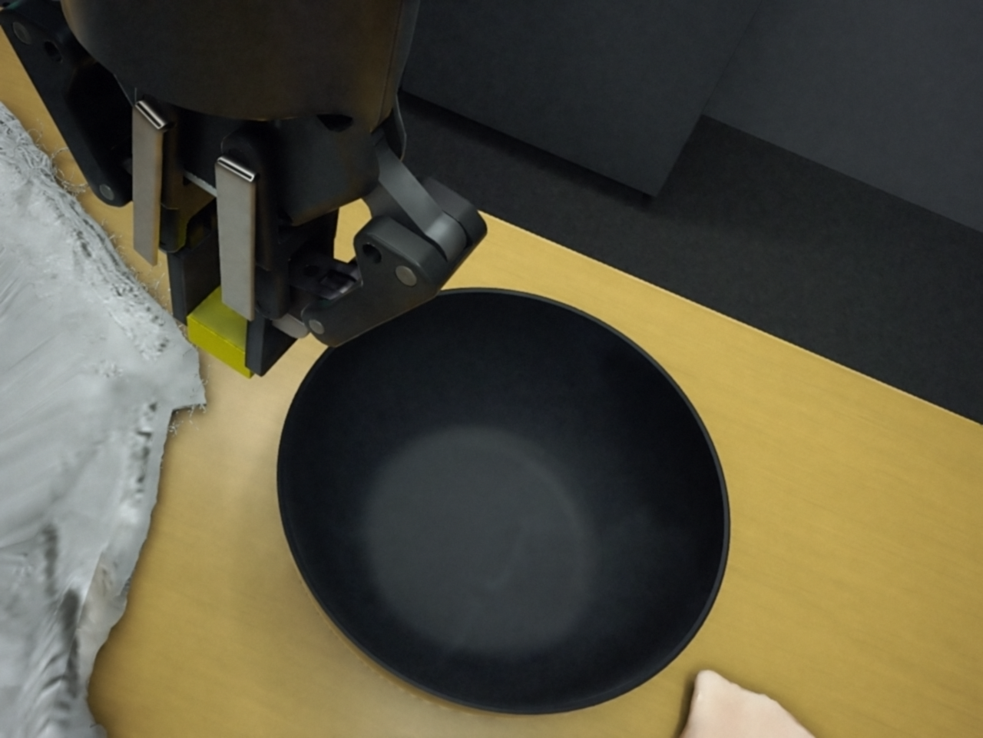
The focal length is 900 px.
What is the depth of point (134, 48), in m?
0.170
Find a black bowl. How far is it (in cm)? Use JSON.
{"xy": [491, 417], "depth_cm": 41.0}
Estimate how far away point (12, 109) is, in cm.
45.8
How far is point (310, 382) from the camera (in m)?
0.331
